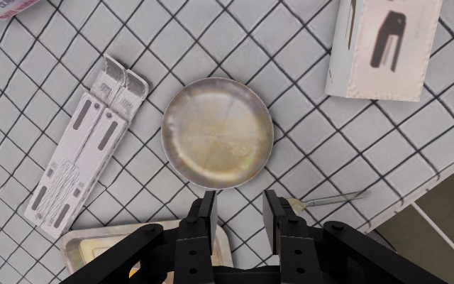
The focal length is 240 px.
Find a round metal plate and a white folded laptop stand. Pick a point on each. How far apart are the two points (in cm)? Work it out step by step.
Round metal plate: pixel (229, 145), depth ≈ 30.3 cm
White folded laptop stand: pixel (59, 205), depth ≈ 33.9 cm
Difference in the image plane ≈ 25.5 cm
Depth difference = 33.9 − 30.3 = 3.6 cm
Distance = √(difference in the image plane² + depth difference²) = √(25.5² + 3.6²) = 25.8 cm
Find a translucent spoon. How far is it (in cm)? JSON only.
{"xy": [333, 199], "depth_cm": 29.8}
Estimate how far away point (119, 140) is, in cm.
31.9
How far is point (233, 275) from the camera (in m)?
0.08
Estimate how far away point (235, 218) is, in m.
0.33
